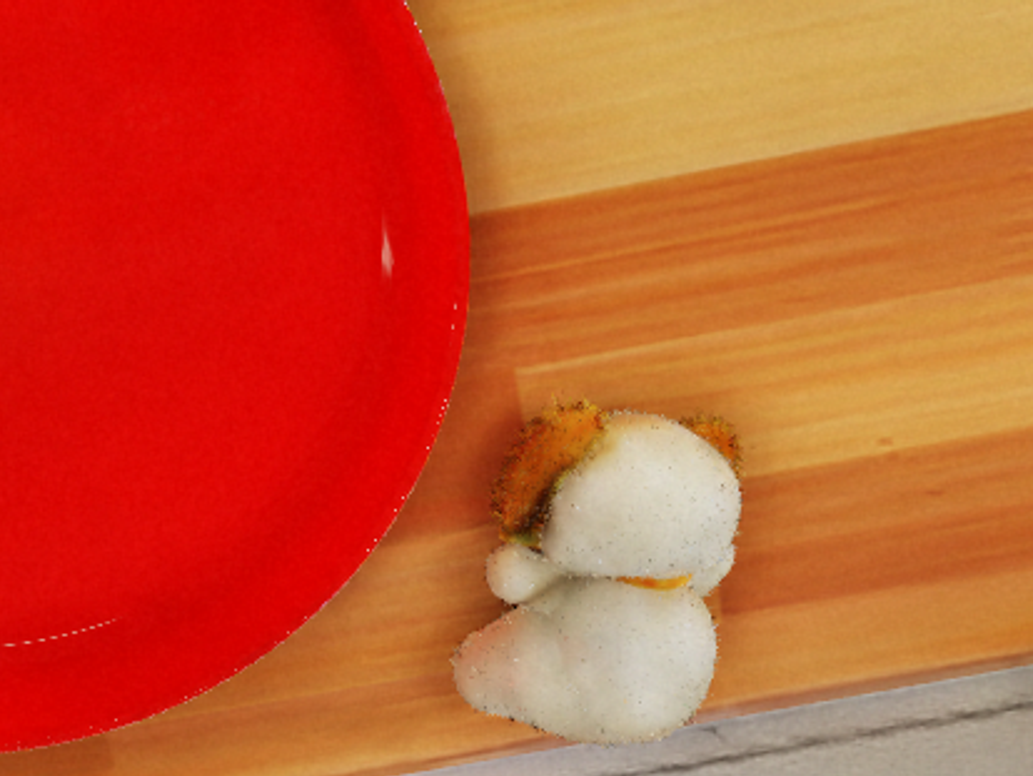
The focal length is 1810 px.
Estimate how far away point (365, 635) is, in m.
0.34
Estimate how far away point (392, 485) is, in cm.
30.9
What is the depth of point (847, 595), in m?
0.34
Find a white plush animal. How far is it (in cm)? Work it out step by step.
Position in the image: (622, 592)
Endpoints: (567, 740), (632, 414)
Apparent size = √((632 − 567)² + (740 − 414)²) = 332 px
True size ≈ 5.9 cm
Depth = focal length × true size ÷ apparent size = 1810 × 5.9 ÷ 332 = 32.2 cm
